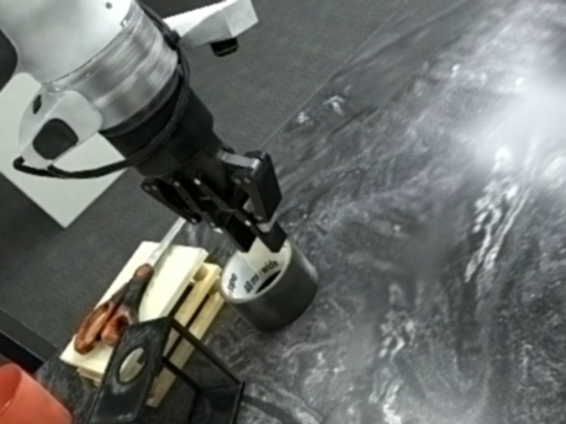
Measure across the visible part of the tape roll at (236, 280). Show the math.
Actual size ≈ 8.5 cm
Edges: (238, 313), (300, 251)
Size in the image = √((300 - 238)² + (313 - 251)²) = 88 px
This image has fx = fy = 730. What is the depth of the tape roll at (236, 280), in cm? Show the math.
Distance from the camera = focal length × actual size / size in the image = 730 × 8.5 / 88 = 70.5 cm
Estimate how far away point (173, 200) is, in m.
0.637
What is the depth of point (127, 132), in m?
0.525
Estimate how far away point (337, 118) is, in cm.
89.7
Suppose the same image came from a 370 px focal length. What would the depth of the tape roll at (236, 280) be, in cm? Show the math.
Distance from the camera = focal length × actual size / size in the image = 370 × 8.5 / 88 = 35.7 cm
